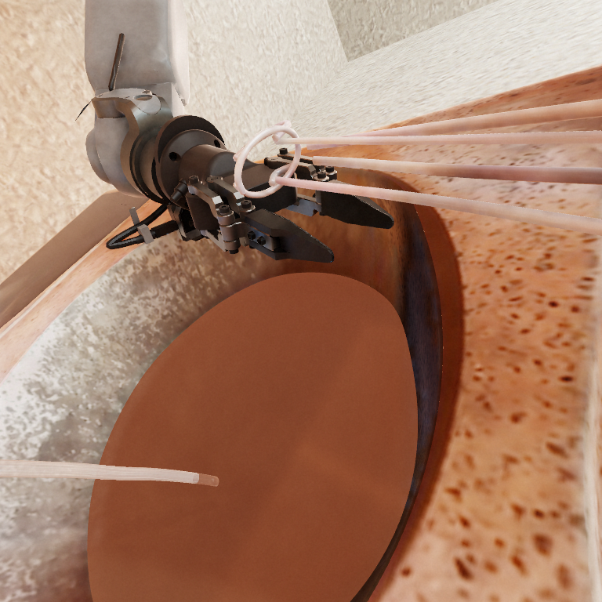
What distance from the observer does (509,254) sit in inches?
6.60

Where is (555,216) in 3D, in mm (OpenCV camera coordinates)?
(61, -20, 83)

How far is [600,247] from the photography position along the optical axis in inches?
5.87

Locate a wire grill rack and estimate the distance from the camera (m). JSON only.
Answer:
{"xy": [593, 226], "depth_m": 0.077}

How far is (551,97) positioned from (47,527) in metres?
0.521

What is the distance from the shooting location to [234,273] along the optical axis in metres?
0.465

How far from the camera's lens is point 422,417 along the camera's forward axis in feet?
0.747

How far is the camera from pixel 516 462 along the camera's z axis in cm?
11.3

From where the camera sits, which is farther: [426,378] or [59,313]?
[59,313]

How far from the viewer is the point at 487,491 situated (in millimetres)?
112

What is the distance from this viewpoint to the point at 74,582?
10.84 inches

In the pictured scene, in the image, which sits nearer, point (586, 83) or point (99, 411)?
point (586, 83)

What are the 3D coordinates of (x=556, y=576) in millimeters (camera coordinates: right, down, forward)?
(68, 74, 92)

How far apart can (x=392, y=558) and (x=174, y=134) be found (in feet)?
1.011

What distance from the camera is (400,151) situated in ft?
0.944

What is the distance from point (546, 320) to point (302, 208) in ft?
0.572

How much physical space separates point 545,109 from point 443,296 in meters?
0.092

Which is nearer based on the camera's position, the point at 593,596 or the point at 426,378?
the point at 593,596
